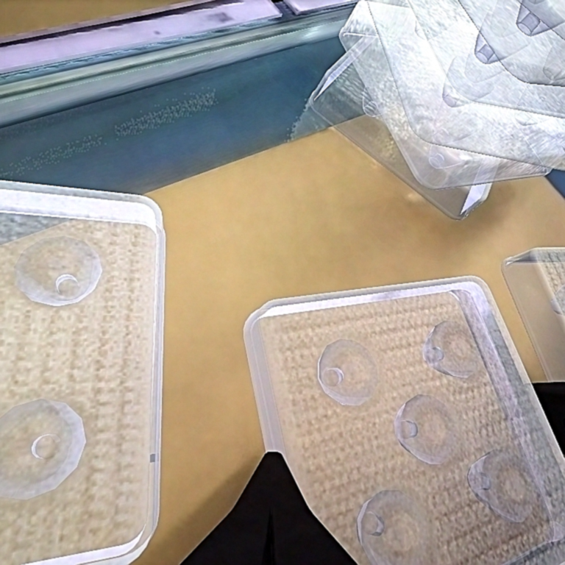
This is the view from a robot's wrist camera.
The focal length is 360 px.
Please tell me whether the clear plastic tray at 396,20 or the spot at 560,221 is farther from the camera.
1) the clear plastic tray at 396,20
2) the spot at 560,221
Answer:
2) the spot at 560,221
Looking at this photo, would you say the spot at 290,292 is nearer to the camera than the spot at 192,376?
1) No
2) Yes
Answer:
1) No
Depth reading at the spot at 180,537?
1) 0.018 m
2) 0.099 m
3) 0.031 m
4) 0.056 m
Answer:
2) 0.099 m
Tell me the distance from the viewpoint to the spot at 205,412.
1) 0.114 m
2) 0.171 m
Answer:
1) 0.114 m
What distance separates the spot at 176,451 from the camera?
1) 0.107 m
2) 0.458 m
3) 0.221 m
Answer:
1) 0.107 m
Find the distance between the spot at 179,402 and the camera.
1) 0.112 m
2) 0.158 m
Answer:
1) 0.112 m
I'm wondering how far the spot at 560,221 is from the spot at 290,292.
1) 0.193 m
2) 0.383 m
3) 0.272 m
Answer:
1) 0.193 m
